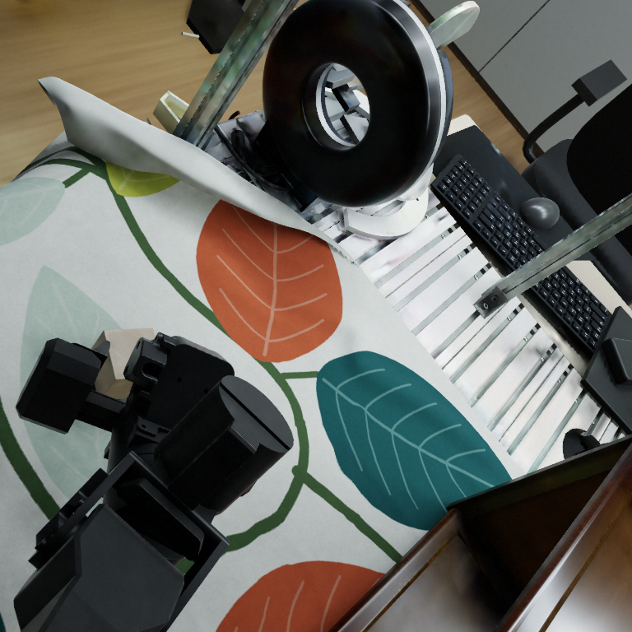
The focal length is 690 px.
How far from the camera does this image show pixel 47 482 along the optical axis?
57.4 centimetres

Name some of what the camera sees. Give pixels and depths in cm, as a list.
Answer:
- mouse (550, 214): 123.8 cm
- black square box (627, 363): 110.3 cm
- keyboard (489, 221): 113.5 cm

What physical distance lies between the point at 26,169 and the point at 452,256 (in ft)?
1.98

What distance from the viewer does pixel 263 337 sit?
0.78 m

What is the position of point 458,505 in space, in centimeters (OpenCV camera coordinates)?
(16.3, 21.7, 79.1)

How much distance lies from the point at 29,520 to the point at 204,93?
490 mm

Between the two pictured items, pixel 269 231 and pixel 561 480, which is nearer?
pixel 561 480

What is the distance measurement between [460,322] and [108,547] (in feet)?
2.40

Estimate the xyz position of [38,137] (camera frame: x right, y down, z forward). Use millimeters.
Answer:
(-669, -429, 1652)

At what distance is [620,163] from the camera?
1.67 metres

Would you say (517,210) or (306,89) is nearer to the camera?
(306,89)

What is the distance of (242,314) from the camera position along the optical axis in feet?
2.54

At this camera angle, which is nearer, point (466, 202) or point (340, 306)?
point (340, 306)

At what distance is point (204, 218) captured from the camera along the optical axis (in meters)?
0.81

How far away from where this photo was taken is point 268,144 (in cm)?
89.6

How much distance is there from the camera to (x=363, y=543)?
0.72 m

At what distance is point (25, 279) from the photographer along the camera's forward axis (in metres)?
0.65

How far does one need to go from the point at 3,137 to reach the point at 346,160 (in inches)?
43.62
